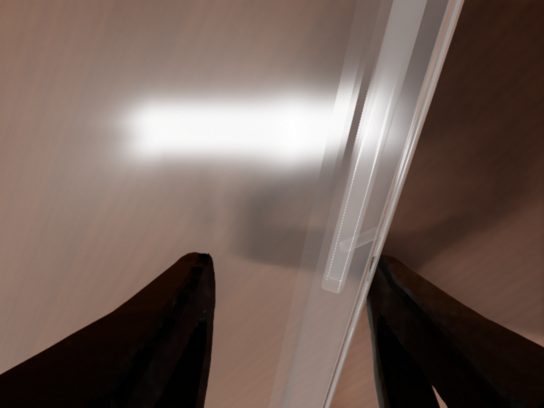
Input: For this image, determine the depth of the spot at pixel x=542, y=272. Report lengths in centimetres.
Output: About 9.6 cm
Input: How far apart are the spot at pixel x=542, y=272 and the spot at pixel x=492, y=194 in real space, point to point? Report lengths in centimetres.
Output: About 2.0 cm
Input: Determine whether the spot at pixel x=454, y=353 is positioned farther from the camera than the spot at pixel x=471, y=259.
Output: No
Input: Compute the depth of the spot at pixel x=421, y=375 in camera coordinates. Report lengths in centimetres.
Output: About 9.1 cm
Input: Distance of the spot at pixel x=188, y=377 from the lens? Report lengths in centimetres.
Output: About 9.0 cm
Input: So how far away from us is the spot at pixel x=399, y=321 in this picture? Report lengths in centimetres.
Output: About 8.1 cm
Input: Checking: how far is the spot at pixel x=492, y=194 from my camera right now? Report lengths in centimetres.
Output: About 9.1 cm
